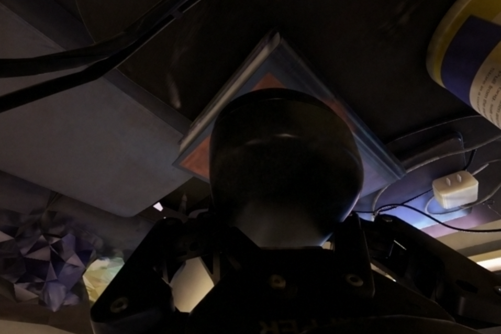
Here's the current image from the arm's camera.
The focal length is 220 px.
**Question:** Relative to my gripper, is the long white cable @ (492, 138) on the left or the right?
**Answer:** right

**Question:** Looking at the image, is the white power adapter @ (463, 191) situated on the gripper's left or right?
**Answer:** right

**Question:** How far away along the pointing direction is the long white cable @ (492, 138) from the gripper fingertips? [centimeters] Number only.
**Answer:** 8.1

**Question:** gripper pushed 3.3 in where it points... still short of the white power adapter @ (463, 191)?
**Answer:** yep

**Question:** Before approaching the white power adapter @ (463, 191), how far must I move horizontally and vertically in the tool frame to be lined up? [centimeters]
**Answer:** right 30.9 / down 5.0

